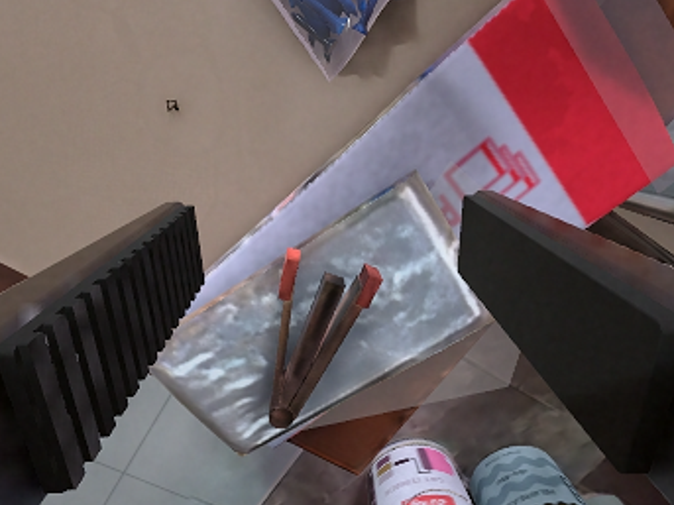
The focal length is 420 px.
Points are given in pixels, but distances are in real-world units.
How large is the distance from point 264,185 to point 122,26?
0.293ft

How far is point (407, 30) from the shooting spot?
18.8 centimetres

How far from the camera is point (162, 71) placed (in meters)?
0.185

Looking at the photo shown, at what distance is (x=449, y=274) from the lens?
0.691ft

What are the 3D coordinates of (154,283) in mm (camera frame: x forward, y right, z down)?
(74, -33, 6)

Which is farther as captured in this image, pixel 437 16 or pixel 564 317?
pixel 437 16

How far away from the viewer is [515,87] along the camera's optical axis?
19.3cm

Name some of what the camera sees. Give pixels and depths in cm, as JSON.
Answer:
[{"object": "dark brown rods", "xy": [289, 403], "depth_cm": 20.9}]

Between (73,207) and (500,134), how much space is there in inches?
8.15

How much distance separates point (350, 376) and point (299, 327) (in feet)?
0.136

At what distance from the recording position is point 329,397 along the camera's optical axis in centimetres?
23.0

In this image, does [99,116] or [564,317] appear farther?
[99,116]

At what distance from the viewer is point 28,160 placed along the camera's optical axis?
0.193 m

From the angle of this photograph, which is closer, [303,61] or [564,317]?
[564,317]

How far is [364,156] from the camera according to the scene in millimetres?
196

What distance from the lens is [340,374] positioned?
225mm

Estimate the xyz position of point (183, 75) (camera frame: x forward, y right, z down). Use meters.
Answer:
(0.187, -0.069, -0.078)

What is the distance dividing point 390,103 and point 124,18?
0.120 metres
